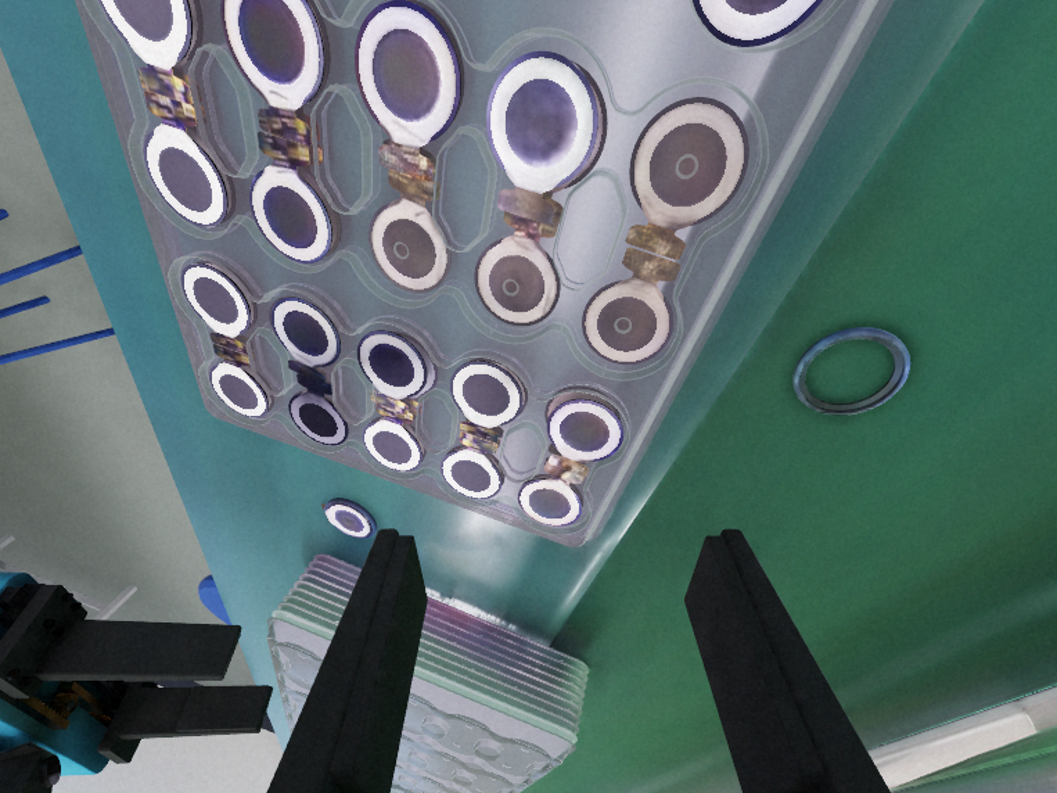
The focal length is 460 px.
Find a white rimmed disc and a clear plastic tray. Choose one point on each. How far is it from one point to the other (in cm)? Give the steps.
White rimmed disc: pixel (546, 125), depth: about 17.6 cm
Clear plastic tray: pixel (403, 244), depth: about 22.4 cm
Difference across the image: about 7.1 cm
Depth difference = 22.4 - 17.6 = 4.8 cm
Straight-line distance = sqrt(difference across the image^2 + depth difference^2) = sqrt(7.1^2 + 4.8^2) = 8.6 cm
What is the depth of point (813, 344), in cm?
23.2
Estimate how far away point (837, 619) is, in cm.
35.3
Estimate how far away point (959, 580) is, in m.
0.301
